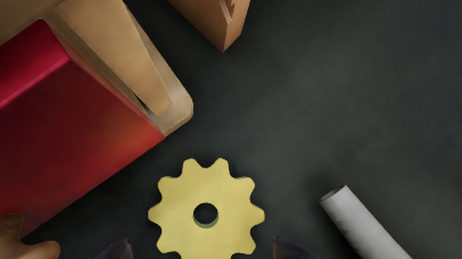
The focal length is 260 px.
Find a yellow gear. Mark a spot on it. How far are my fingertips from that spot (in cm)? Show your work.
Where the fingertips would meet: pixel (200, 240), depth ≈ 11.4 cm
Yellow gear: pixel (183, 198), depth ≈ 12.0 cm
Forward = object depth − fingertip depth = 12.0 − 11.4 = 0.6 cm
Right of the fingertips ≈ -0.8 cm
Down from the fingertips ≈ -1.7 cm
Distance = √(forward² + right² + down²) = √(0.6² + (-0.8)² + (-1.7)²) = 2.0 cm
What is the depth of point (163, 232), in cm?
12.0
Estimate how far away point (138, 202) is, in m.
0.13
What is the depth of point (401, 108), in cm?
12.9
